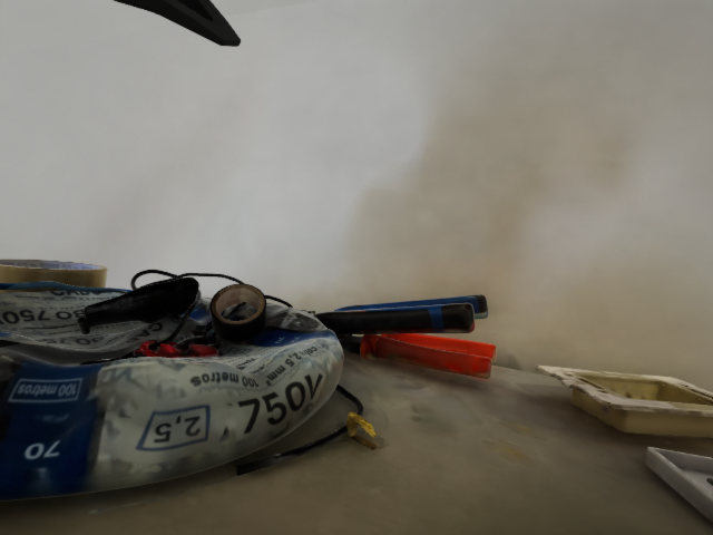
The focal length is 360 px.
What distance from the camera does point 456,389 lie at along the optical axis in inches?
10.30

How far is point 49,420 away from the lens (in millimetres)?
116

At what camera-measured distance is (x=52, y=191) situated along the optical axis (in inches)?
24.70

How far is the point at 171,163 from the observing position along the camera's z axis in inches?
20.82

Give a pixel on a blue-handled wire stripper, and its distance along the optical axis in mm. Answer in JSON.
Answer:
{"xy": [467, 310], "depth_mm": 254}

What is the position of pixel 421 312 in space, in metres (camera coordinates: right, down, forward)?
(0.050, 0.035, 0.272)

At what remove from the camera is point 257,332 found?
26.7 centimetres

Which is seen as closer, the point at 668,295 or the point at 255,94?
the point at 668,295

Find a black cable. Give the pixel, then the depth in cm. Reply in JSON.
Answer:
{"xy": [259, 463], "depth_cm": 14.1}

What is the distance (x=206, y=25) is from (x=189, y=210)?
38.3 centimetres

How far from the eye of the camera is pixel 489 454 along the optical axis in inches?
6.88

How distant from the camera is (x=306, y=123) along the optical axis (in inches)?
17.63

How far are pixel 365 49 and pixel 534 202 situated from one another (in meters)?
0.262

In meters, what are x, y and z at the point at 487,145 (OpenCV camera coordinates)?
(0.137, -0.127, 0.372)

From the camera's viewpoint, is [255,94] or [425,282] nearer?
[425,282]

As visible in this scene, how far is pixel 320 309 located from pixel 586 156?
32.3 cm

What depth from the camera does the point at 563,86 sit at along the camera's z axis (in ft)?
1.140

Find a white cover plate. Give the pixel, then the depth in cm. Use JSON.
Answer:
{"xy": [689, 480], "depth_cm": 15.3}

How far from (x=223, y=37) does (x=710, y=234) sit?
1.318 feet

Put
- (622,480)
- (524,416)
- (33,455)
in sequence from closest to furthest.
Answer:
(33,455) < (622,480) < (524,416)
